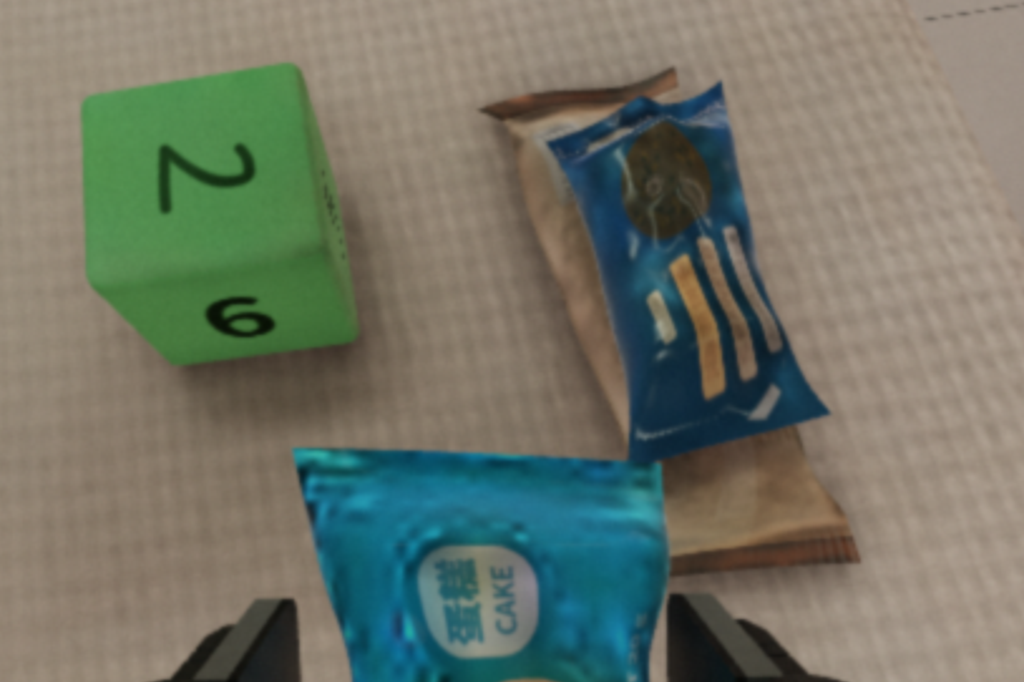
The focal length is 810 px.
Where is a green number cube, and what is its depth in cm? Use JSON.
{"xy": [250, 245], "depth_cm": 23.8}
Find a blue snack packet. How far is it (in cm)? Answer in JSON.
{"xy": [678, 320], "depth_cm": 23.0}
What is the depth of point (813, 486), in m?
0.255
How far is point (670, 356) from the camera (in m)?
0.230
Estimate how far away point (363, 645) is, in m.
0.138
